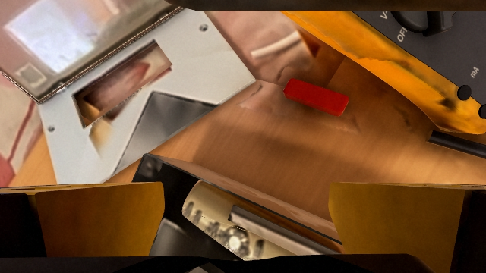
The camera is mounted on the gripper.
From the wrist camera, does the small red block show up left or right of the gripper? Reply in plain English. The small red block is positioned to the gripper's right.
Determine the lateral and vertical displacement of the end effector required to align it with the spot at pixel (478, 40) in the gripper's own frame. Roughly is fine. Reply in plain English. The planar move that aligns the end effector with the spot at pixel (478, 40) is 13cm to the right and 7cm up.
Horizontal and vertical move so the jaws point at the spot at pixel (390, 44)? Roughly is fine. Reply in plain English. The planar move that aligns the end effector with the spot at pixel (390, 44) is 7cm to the right and 7cm up.
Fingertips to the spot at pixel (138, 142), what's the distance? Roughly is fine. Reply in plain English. The distance from the fingertips to the spot at pixel (138, 142) is 17cm.
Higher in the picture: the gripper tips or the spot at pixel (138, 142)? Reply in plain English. In the picture, the spot at pixel (138, 142) appears higher than the gripper tips.
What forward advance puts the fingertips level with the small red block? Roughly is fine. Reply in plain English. Measured along the approach axis, the fingertips are short of the small red block by 8cm.
